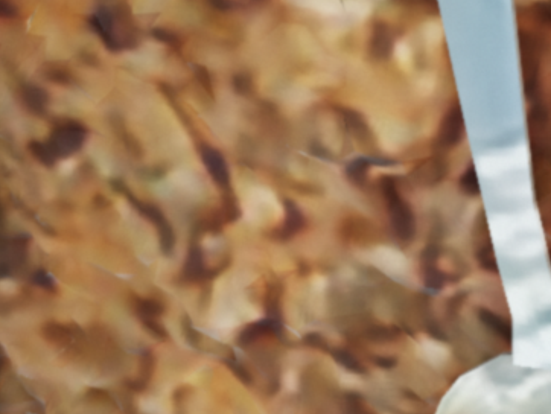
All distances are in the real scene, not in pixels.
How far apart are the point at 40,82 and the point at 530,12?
0.408ft

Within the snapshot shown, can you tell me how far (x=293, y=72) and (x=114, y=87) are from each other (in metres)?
0.052

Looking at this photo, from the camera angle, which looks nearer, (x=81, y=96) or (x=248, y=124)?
(x=248, y=124)

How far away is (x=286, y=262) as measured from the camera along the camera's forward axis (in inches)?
11.04

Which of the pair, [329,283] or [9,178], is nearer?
[329,283]

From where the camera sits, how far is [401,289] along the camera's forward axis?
0.274m

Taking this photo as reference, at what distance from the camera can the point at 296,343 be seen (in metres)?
0.294

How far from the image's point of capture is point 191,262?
294 millimetres

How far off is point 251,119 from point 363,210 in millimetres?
34

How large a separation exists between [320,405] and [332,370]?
0.011 meters

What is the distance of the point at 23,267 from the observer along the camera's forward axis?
1.084 ft

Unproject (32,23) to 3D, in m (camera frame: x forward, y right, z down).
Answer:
(0.285, -0.059, -0.045)

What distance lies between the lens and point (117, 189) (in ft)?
0.987

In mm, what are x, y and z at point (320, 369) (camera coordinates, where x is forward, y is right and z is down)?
(298, 12, 42)

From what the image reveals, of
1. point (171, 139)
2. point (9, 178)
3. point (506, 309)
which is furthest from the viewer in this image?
point (9, 178)

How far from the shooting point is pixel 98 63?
0.929 ft

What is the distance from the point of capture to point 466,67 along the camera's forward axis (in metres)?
0.214

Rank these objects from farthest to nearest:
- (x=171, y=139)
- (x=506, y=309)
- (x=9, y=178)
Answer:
(x=9, y=178) → (x=171, y=139) → (x=506, y=309)

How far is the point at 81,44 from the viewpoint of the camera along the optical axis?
284 millimetres

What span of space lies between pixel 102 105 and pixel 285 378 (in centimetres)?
8.4

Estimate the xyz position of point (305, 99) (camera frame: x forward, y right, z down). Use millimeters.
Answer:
(259, 7, -24)

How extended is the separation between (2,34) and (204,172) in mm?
63

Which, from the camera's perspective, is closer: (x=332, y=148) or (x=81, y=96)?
(x=332, y=148)
